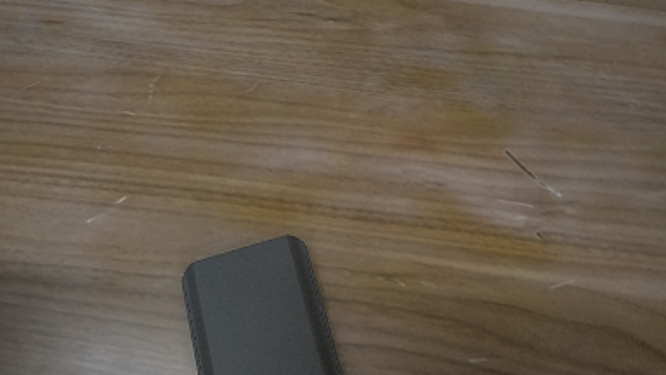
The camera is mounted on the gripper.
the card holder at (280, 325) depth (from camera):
8.6 in
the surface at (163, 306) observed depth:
9.0 in
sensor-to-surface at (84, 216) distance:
9.7 in
